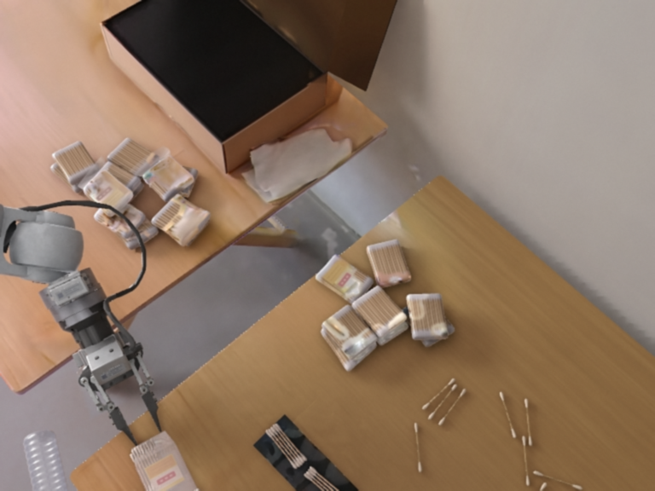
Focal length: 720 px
Tell me how far into the scene the white crumpled paper at (x=271, y=177) sits, measured from the camera. Answer in millimetres.
Approximately 1226mm.
How far is the filled bag at (x=177, y=210) from where the picture was taken in millimetres?
Depth: 1164mm.
Depth estimate for the black rectangular sheet at (x=291, y=432), please. Answer in millimetres.
1025mm, roughly.
What's the distance to the point at (x=190, y=66) from the camera position in millimetres?
The point at (x=190, y=66) sits about 1247mm away.
Estimate the camera's range to the point at (x=398, y=326). Answer in millimetres.
That's 1098mm.
In terms of depth, which comes first from the camera: the point at (x=378, y=263) or the point at (x=57, y=58)?
The point at (x=378, y=263) is closer.
checking depth order, the point at (x=126, y=77) or the point at (x=345, y=400) nearer the camera?
The closer one is the point at (x=345, y=400).
